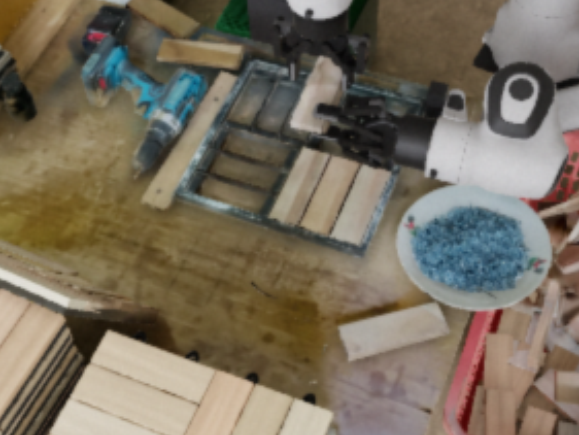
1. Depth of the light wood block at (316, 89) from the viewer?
approx. 1.48 m
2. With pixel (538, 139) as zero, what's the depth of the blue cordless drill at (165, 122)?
approx. 0.25 m
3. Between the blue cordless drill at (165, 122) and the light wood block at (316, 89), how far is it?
approx. 0.28 m
